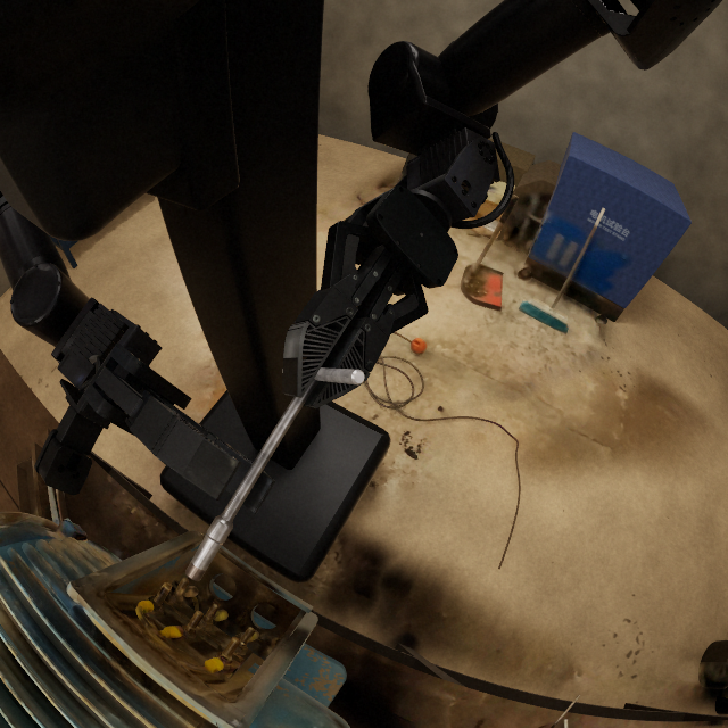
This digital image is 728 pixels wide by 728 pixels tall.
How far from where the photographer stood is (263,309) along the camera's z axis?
1.728ft

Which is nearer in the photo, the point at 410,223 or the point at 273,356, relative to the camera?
the point at 410,223

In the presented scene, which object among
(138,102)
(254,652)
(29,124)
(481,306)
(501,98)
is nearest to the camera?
(29,124)

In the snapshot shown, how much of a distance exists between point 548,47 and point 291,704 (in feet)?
1.778

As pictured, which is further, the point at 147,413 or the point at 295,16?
the point at 295,16

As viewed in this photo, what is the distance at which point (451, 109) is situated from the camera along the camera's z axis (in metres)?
0.269

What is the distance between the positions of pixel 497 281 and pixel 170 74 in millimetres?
2003

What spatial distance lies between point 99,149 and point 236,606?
38.1 centimetres

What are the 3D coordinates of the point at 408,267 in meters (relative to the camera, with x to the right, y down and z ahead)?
(0.034, -0.072, 0.274)

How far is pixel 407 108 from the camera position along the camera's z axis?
0.884 ft

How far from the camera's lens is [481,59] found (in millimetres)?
240

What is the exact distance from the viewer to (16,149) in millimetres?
132

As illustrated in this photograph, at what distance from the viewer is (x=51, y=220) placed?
7.34 inches

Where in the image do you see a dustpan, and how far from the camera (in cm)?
(489,284), 194.6 cm

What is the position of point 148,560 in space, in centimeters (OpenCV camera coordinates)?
(-15.7, 14.3, 21.6)

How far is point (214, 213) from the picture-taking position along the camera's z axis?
0.371 meters

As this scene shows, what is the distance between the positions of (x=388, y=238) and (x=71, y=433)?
0.321 metres

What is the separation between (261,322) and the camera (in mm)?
538
